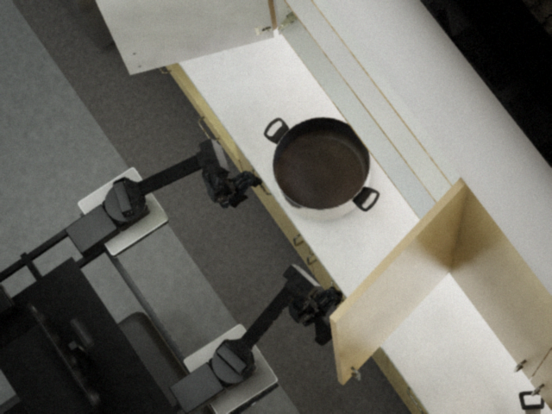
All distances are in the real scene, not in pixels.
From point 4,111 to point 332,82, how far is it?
1.815 meters

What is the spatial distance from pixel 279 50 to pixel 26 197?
4.463 ft

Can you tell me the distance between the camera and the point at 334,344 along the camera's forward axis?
3.466 m

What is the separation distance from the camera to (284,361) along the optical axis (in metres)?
5.264

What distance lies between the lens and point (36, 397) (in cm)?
425.2

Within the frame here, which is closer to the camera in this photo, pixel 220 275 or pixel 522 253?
pixel 522 253

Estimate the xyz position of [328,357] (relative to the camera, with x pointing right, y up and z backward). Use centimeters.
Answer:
(19.0, -54.9, -525.8)

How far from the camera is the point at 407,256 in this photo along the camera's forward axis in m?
3.292

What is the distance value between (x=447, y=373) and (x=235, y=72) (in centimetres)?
118.2

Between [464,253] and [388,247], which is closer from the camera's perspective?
[464,253]

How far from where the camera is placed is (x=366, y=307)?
3.352 metres

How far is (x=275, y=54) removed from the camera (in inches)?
183.56

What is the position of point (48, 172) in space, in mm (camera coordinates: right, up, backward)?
(-871, 131, -5520)

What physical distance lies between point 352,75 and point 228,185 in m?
0.742

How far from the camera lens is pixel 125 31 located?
4025mm

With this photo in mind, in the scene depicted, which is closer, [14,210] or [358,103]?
[358,103]

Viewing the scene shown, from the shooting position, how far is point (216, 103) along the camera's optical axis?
15.197 ft
